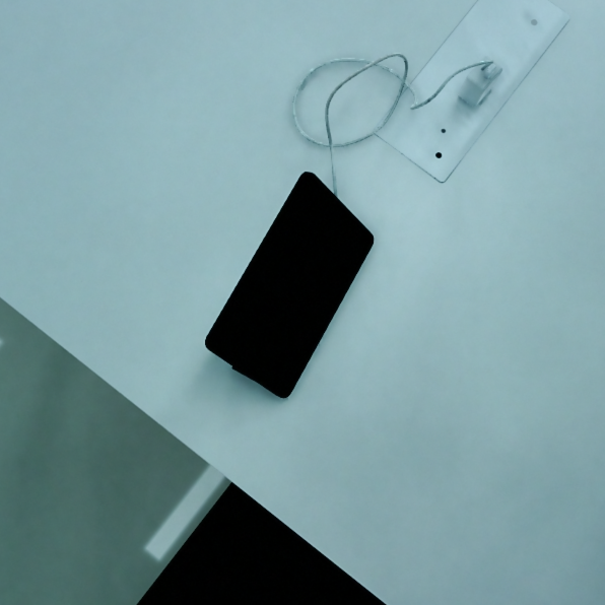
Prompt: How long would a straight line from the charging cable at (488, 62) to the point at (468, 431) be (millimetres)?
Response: The direct distance between the charging cable at (488, 62) and the point at (468, 431) works out to 439 mm.

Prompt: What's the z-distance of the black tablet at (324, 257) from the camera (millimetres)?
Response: The image puts the black tablet at (324, 257) at a depth of 967 mm.

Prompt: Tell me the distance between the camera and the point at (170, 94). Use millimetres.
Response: Measured from the camera, the point at (170, 94) is 1054 mm away.

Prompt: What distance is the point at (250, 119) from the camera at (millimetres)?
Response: In this image, the depth of the point at (250, 119) is roughly 1052 mm.

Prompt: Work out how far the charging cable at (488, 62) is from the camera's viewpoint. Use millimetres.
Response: The distance between the lens and the charging cable at (488, 62) is 972 mm.

